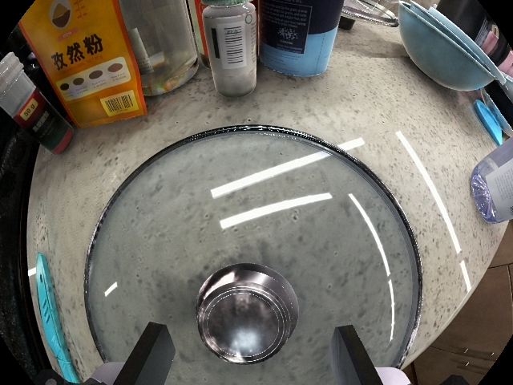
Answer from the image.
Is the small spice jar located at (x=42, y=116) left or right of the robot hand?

left

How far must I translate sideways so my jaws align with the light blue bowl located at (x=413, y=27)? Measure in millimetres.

right by 233 millimetres

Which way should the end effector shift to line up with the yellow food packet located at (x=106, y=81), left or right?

left

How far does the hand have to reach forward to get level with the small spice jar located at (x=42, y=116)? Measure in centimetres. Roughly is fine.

6 centimetres

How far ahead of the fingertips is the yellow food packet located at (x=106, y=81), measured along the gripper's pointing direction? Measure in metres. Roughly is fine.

0.08 metres

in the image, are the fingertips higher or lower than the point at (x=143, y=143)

lower

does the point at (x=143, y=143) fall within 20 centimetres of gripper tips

yes

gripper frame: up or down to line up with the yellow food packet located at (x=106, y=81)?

up

